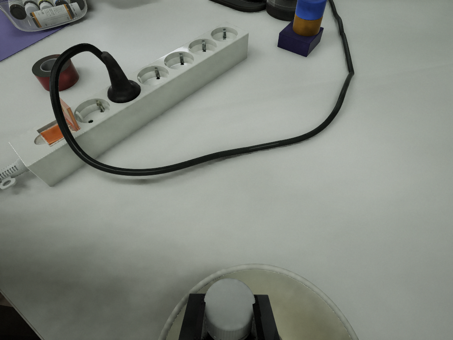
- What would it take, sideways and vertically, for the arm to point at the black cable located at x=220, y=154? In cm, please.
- Left: 0.8 centimetres, then up: 5.8 centimetres
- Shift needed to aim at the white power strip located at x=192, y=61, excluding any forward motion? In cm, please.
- Left: 4.7 centimetres, then up: 18.0 centimetres
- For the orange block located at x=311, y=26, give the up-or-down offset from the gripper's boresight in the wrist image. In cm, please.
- Up: 23.8 centimetres
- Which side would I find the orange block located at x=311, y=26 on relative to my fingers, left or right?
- Right
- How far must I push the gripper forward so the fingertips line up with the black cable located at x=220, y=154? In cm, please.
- Around 18.1 centimetres
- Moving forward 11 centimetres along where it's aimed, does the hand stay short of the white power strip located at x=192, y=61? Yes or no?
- Yes
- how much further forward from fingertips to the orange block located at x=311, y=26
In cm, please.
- Around 29.6 centimetres
